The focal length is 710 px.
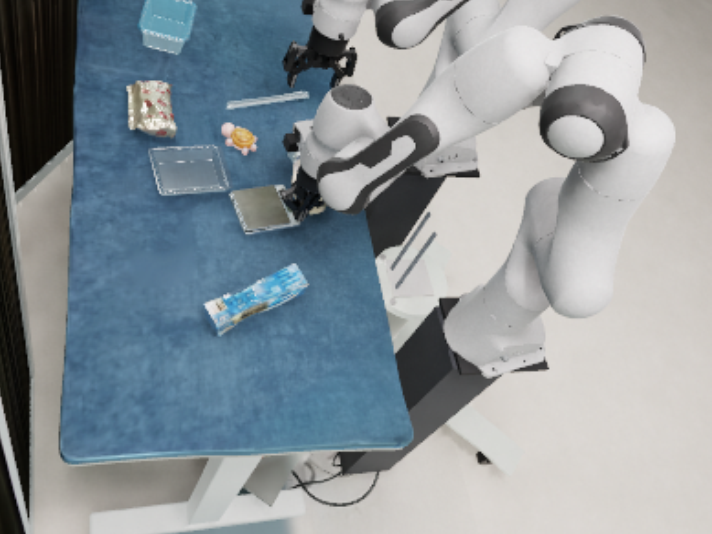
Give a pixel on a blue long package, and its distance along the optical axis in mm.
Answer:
[240,299], 1281 mm

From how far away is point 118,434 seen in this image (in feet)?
3.690

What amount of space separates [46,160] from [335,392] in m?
1.326

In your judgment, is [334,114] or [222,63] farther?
[222,63]

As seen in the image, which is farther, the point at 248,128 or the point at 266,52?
the point at 266,52

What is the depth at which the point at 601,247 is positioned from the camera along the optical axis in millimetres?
1079

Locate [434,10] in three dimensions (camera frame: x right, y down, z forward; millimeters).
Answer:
(135, -443, 1229)

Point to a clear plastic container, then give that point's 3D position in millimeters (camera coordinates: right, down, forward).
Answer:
(172, 170), at (-362, -190, 1396)

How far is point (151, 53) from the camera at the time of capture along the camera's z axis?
1.588m

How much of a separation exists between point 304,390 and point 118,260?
1.364 feet

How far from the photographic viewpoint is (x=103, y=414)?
3.721ft

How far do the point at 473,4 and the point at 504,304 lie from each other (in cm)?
60.0

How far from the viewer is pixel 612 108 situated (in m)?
0.857

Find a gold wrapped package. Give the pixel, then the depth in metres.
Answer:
[154,114], 1.444 metres

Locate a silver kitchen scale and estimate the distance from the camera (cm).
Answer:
(251, 216), 141.4 cm

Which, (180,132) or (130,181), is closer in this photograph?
(130,181)

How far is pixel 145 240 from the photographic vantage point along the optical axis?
1.329 meters

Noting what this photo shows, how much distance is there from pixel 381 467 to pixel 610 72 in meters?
1.379

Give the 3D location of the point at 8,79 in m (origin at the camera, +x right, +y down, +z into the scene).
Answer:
(-0.839, -0.453, 1.691)

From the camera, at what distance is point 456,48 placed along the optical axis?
1.435 m

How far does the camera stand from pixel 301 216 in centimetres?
142.1
